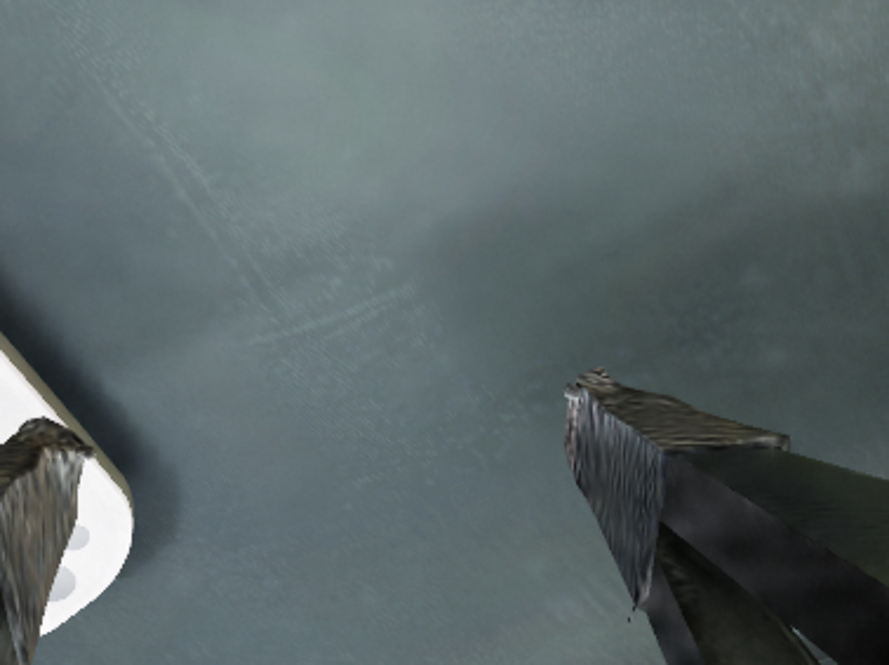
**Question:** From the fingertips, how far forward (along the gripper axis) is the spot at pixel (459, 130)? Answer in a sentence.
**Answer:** Only counting the approach direction, the spot at pixel (459, 130) is forward of the fingertip plane by 111 mm.

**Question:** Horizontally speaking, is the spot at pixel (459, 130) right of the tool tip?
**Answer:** yes

